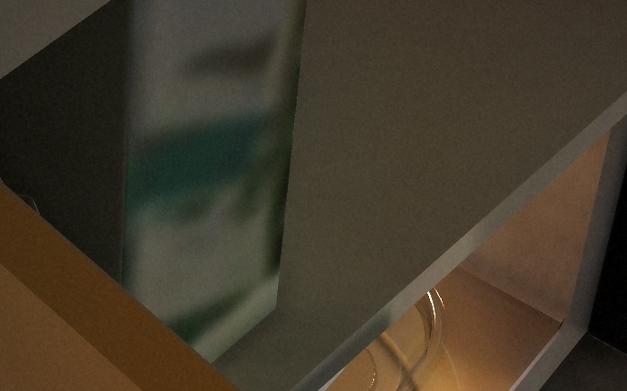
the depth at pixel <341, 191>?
Approximately 1108 mm.
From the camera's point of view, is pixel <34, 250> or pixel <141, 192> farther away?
Pixel <141, 192>.
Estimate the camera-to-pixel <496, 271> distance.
Approximately 1433 mm.
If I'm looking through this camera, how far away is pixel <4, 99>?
Approximately 921 mm.
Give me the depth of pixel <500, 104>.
Approximately 1151 mm.
